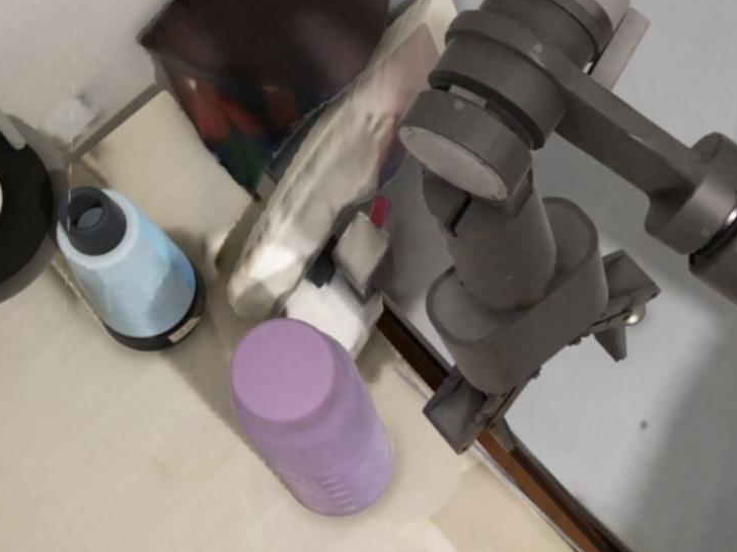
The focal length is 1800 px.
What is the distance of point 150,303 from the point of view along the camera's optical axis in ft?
3.62

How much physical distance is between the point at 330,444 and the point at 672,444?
0.28 metres

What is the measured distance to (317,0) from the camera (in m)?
1.16

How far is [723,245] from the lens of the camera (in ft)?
2.46

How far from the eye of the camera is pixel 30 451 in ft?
3.81

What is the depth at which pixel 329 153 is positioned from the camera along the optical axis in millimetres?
1146

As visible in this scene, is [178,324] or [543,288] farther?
[178,324]

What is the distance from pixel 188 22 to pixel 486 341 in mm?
390

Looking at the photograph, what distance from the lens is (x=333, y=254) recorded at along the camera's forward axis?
112.8cm

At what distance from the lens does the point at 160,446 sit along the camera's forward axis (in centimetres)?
115.2

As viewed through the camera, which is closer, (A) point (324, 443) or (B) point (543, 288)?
(B) point (543, 288)

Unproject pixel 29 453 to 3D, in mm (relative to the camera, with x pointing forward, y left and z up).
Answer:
(1160, 218, -114)

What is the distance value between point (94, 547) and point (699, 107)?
1.601 ft

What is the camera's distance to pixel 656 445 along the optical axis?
3.700 ft

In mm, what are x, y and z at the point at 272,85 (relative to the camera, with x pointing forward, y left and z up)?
(1172, 63, 124)
